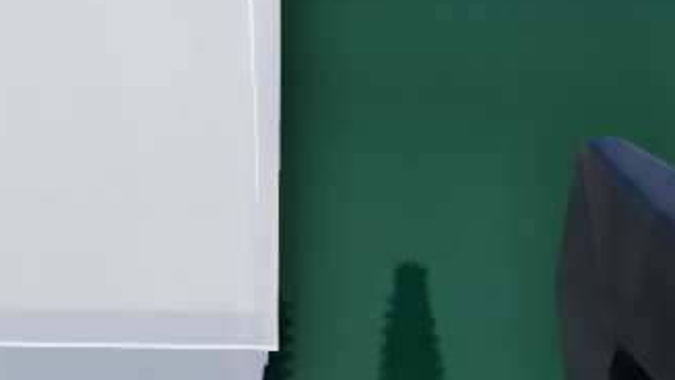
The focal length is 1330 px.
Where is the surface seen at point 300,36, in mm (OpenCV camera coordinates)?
(-4, -17, 144)

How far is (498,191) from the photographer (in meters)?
0.144

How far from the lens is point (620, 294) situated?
0.081m

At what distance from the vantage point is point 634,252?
0.078 meters

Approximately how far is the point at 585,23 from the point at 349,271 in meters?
0.037

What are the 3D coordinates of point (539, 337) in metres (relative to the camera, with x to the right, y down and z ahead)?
(0.021, 0.015, 0.142)

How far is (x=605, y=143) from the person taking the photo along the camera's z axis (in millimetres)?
88

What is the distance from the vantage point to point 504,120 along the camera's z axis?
0.474 ft

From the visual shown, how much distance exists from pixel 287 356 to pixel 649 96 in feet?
0.157

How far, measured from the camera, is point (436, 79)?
0.474ft

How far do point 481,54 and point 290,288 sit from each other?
1.29 inches

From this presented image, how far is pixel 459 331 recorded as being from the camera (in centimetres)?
14.1

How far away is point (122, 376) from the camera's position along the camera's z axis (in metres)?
0.121
